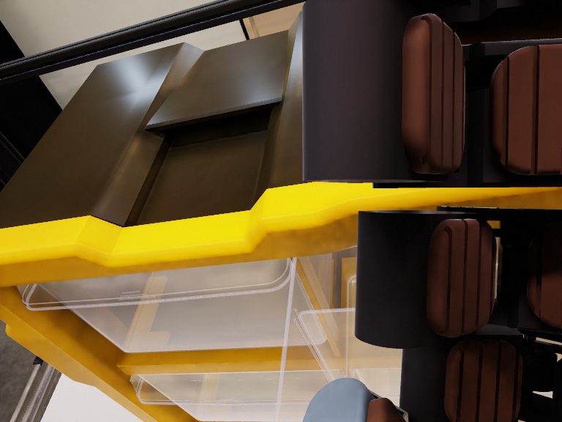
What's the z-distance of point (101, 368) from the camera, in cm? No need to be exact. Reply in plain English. In this image, the depth of point (101, 368) is roughly 23 cm.
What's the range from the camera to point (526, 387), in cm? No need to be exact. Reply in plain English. Point (526, 387) lies at roughly 10 cm from the camera.
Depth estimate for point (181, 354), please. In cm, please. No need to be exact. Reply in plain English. Point (181, 354) is at a depth of 23 cm.
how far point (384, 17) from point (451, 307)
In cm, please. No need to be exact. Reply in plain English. The distance separating point (384, 17) and point (451, 307) is roughly 4 cm.
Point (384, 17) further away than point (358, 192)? no
